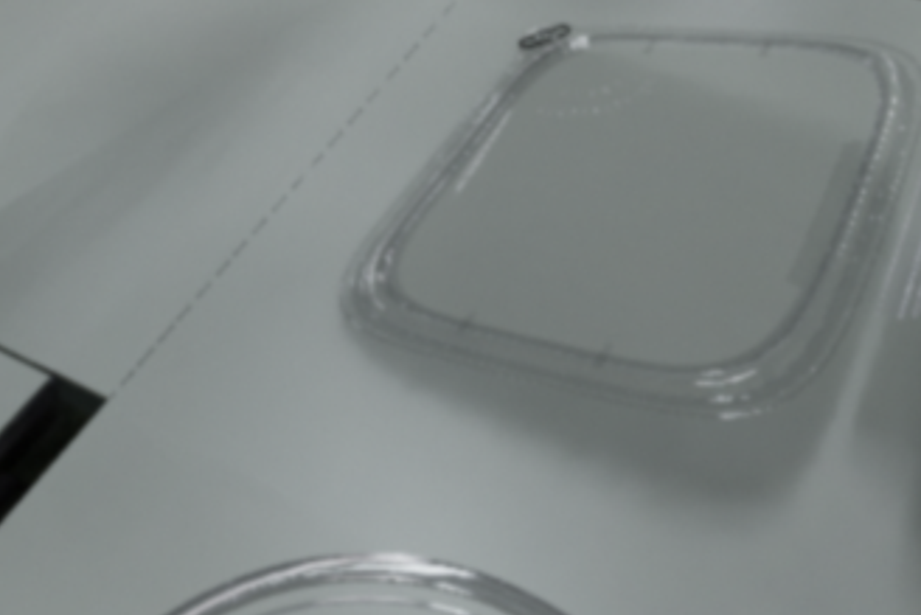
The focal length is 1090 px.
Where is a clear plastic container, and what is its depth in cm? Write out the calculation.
Pixel: (546, 220)
Edge pixels: (440, 146), (878, 255)
Size in the image = √((878 - 440)² + (255 - 146)²) = 451 px
Actual size ≈ 14.4 cm
Distance from the camera = focal length × actual size / size in the image = 1090 × 14.4 / 451 = 34.8 cm
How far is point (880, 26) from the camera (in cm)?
44.0
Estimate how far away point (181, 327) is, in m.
0.33
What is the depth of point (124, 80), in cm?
39.9
